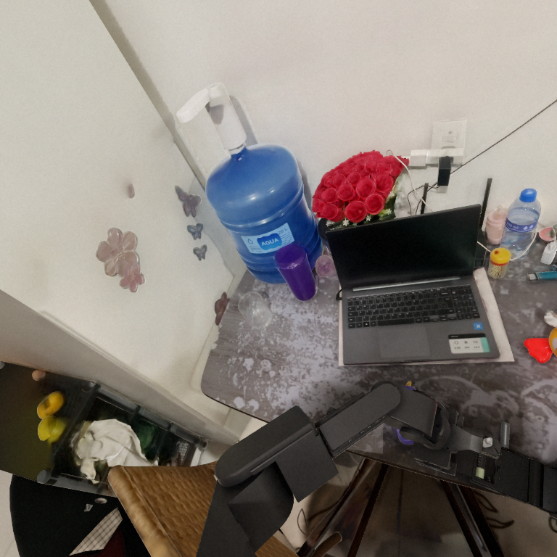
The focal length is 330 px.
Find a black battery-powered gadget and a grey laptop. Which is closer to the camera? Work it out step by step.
Black battery-powered gadget: at (508, 473), depth ≈ 60.9 cm
Grey laptop: at (414, 324), depth ≈ 85.7 cm
Depths: 60.9 < 85.7
Closer to the camera: black battery-powered gadget
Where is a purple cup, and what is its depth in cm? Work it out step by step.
Location: (291, 254)
Edges: (282, 277), (310, 268)
Apparent size = √((310 − 282)² + (277 − 268)²) = 29 px
Physical size ≈ 8.6 cm
Depth = focal length × physical size / apparent size = 330 × 8.6 / 29 = 97.9 cm
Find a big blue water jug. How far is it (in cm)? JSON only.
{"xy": [249, 206], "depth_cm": 84.9}
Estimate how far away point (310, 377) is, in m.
0.881
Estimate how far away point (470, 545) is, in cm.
102.4
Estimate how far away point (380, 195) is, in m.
0.763
